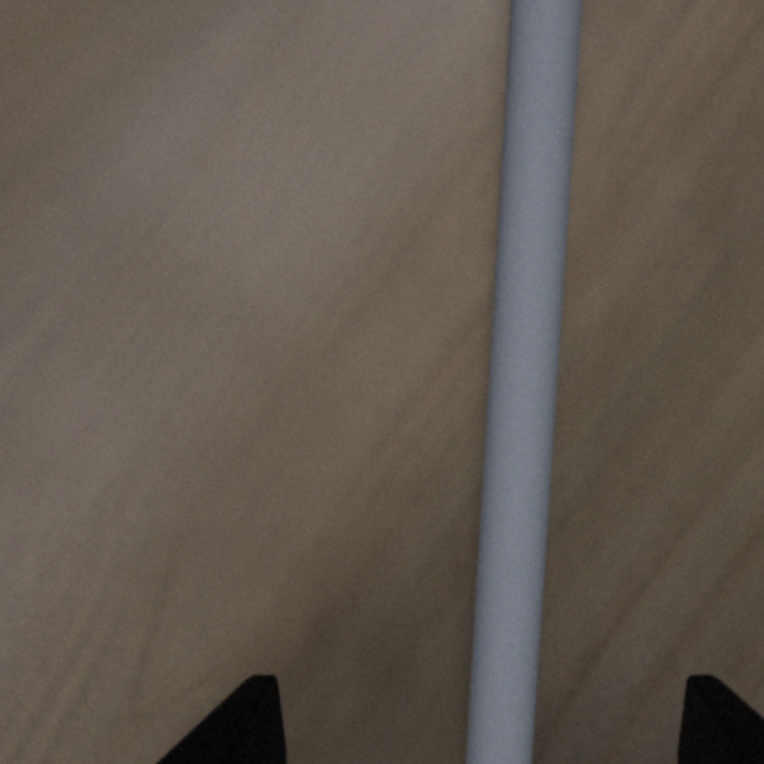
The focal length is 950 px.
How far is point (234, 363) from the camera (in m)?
0.165
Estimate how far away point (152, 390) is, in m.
0.164
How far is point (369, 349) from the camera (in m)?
0.167
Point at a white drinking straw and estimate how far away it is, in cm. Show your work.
Position in the image: (554, 80)
Edges: (485, 417), (553, 422)
Size in pixels = sqrt((553 - 485)**2 + (422 - 417)**2) = 68 px
True size ~ 1.2 cm
Distance from the camera = focal length * true size / size in pixels = 950 * 1.2 / 68 = 16.8 cm
